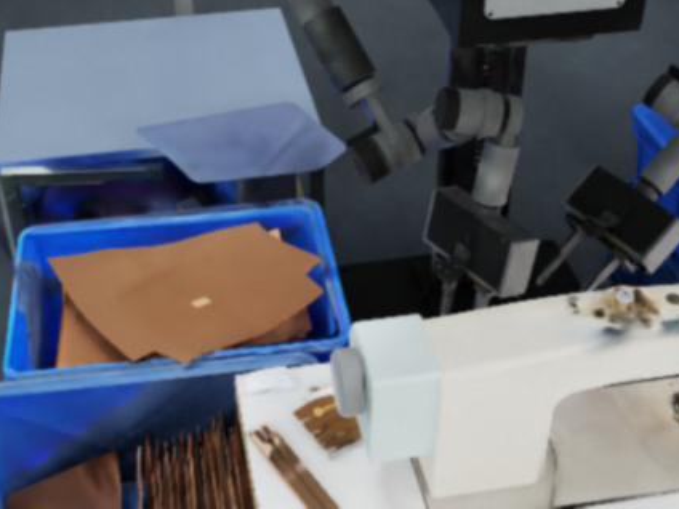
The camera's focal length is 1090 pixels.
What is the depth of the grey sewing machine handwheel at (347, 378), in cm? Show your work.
Actual size ≈ 7.6 cm
Opposite edges: (343, 347), (353, 415)
Size in pixels = √((353 − 343)² + (415 − 347)²) = 69 px
Distance = focal length × actual size / size in pixels = 1090 × 7.6 / 69 = 120.1 cm
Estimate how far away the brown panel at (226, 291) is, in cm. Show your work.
Actual size ≈ 35.6 cm
Opposite edges: (83, 316), (309, 277)
Size in pixels = √((309 − 83)² + (316 − 277)²) = 229 px
Distance = focal length × actual size / size in pixels = 1090 × 35.6 / 229 = 169.4 cm
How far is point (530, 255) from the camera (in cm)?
135.4
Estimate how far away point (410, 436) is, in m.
1.241
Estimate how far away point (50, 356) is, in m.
1.837
